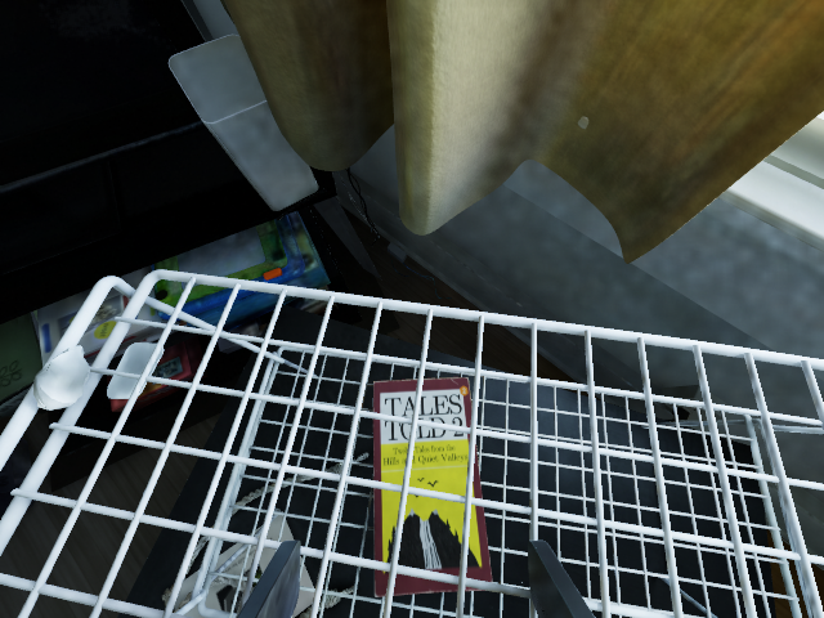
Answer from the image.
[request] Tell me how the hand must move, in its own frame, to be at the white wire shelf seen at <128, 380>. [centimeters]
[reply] 14.1 cm to the left, 6.4 cm up, 1.3 cm forward
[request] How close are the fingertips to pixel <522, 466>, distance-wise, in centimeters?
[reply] ~41.6 cm
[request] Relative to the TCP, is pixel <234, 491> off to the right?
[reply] no
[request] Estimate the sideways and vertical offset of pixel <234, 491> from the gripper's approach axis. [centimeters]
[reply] 18.3 cm to the left, 7.6 cm down
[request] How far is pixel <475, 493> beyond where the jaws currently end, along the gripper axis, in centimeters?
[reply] ~15.3 cm
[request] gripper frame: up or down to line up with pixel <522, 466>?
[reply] down
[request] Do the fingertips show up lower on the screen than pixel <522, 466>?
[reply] yes
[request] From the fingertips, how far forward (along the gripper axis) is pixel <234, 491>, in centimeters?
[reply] ~17.0 cm
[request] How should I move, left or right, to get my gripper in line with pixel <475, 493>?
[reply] right
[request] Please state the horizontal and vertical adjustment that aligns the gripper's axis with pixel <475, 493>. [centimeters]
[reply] 6.0 cm to the right, 6.9 cm down
